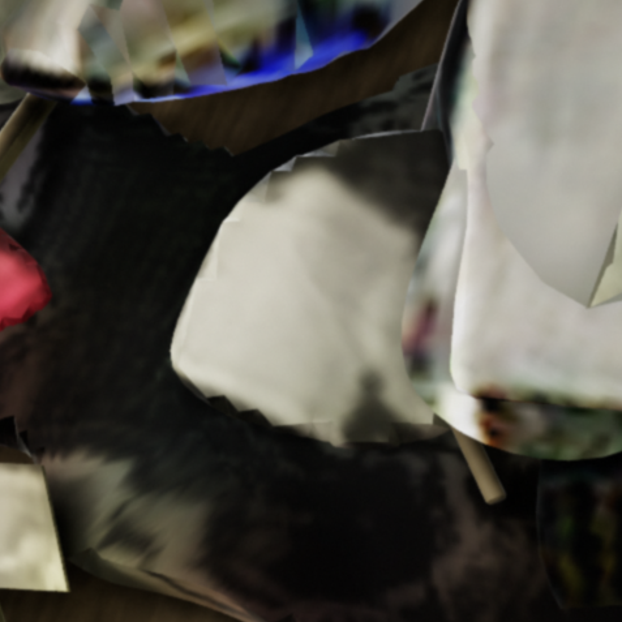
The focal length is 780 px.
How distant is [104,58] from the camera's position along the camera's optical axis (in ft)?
0.772

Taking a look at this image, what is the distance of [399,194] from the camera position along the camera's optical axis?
0.220 m

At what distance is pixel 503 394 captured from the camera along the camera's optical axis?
0.188 m

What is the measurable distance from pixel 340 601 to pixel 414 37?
19.9cm

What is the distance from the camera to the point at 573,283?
0.651 ft

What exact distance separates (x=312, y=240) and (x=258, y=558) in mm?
86

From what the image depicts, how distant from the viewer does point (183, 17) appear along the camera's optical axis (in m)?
0.235

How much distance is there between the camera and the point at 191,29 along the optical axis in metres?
0.239

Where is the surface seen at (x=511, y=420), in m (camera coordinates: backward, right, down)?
(-0.187, 0.045, 0.026)

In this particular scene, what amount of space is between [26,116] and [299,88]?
0.096 metres

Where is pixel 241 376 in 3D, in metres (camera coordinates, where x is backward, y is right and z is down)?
(-0.215, -0.019, 0.018)

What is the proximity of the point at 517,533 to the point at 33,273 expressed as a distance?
159 mm

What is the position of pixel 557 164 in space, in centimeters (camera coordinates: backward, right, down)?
(-21.0, 5.8, -3.4)

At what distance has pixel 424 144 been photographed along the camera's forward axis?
0.223 meters

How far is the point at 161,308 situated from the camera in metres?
0.235

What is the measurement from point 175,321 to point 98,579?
81 millimetres

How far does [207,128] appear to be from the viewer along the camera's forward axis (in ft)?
0.945

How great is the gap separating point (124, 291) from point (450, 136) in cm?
10.1
